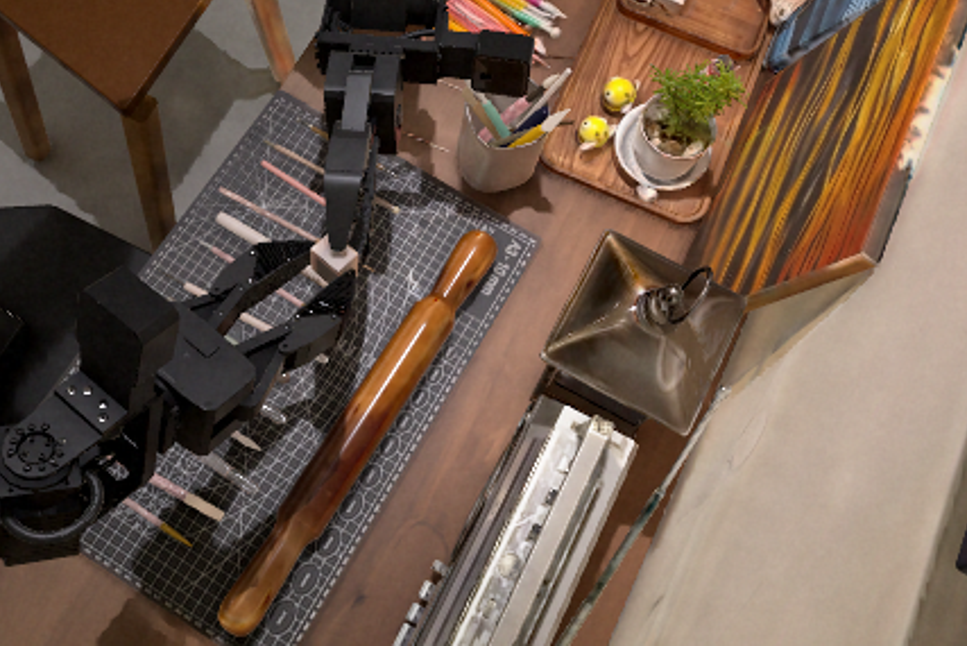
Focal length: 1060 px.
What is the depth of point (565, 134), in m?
1.04
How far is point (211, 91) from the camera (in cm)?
189.2
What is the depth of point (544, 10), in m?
1.10
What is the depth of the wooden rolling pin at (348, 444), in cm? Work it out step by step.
Physical size ≈ 40.0 cm
Opposite edges: (228, 632), (485, 231)
Apparent size = √((485 - 228)² + (632 - 231)²) = 476 px
Depth = focal length × physical size / apparent size = 1060 × 40.0 / 476 = 89.1 cm
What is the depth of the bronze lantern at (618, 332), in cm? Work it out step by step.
Physical size ≈ 12.2 cm
Opposite edges: (564, 308), (714, 376)
Apparent size = √((714 - 564)² + (376 - 308)²) = 165 px
Depth = focal length × physical size / apparent size = 1060 × 12.2 / 165 = 78.4 cm
